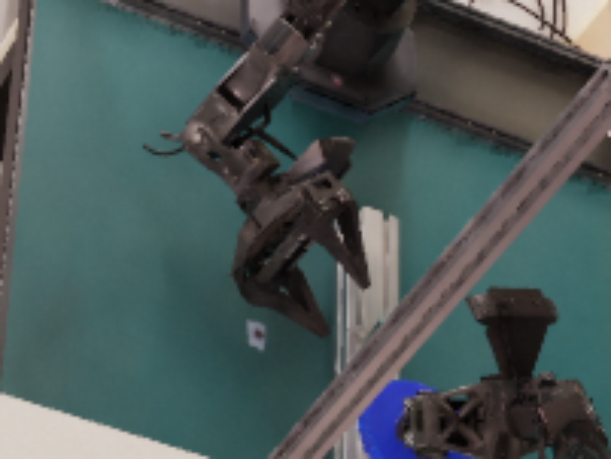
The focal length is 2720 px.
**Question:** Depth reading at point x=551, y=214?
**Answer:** About 2.98 m.

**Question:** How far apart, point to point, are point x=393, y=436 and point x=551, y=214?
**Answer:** About 0.53 m.

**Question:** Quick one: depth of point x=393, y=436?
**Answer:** About 2.53 m.

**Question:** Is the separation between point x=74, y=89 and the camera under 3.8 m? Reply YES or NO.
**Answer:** YES.

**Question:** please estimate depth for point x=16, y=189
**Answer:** About 2.63 m.

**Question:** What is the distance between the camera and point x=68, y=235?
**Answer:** About 2.62 m.

